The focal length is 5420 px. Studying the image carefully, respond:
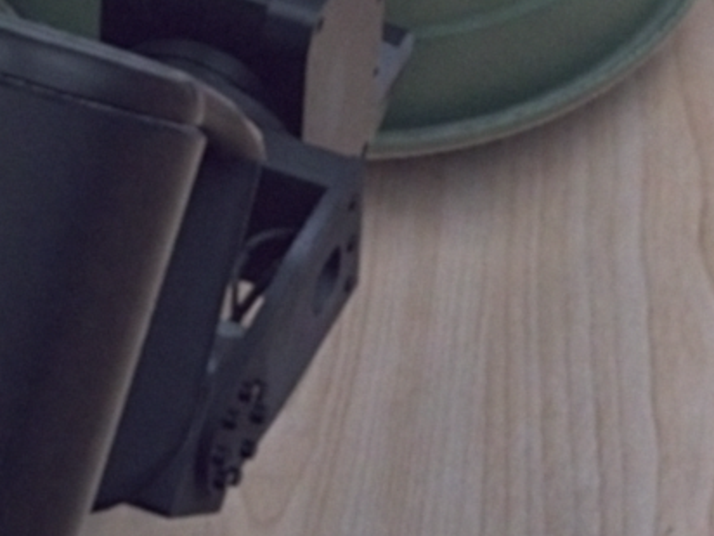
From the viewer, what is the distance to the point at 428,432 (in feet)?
4.576

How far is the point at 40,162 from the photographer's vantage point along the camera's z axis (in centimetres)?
108.8

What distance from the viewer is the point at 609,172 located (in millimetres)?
1446

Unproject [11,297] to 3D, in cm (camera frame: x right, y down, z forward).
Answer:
(-7.0, 0.6, 109.1)

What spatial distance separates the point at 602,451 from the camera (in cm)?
138.7

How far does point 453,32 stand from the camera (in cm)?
139.9

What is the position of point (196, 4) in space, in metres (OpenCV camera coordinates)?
(-0.037, -0.061, 1.254)

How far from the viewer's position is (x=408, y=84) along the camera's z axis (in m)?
1.408

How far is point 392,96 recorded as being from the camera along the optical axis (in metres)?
1.410

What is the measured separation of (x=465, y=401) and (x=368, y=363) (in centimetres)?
2.9

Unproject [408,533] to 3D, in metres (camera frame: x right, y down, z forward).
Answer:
(0.013, 0.067, 1.375)

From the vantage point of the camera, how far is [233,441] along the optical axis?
1204mm

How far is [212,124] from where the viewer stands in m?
1.141
